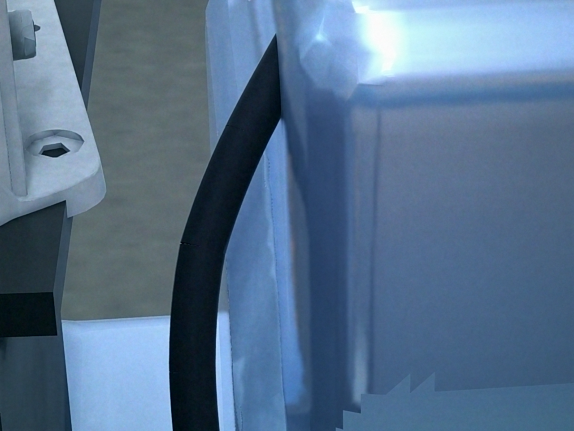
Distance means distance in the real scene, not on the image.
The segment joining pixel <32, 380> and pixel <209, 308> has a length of 7.7 centimetres.
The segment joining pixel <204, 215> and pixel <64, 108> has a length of 7.5 centimetres.
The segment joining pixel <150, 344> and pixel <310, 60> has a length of 54.1 centimetres.
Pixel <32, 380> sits 56.7 centimetres from the camera.
